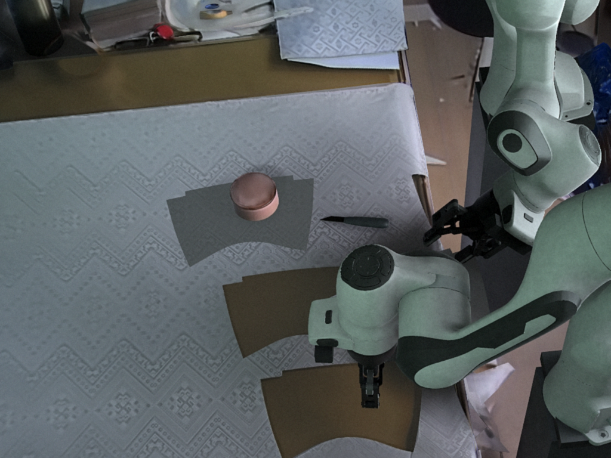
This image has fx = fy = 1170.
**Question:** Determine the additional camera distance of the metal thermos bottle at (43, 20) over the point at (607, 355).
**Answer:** About 0.8 m.

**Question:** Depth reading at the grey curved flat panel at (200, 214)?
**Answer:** About 2.3 m.

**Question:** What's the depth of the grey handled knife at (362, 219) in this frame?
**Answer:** About 2.2 m.

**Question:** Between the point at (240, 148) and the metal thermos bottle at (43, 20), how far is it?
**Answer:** About 0.5 m.

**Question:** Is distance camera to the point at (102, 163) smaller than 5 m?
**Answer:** Yes.

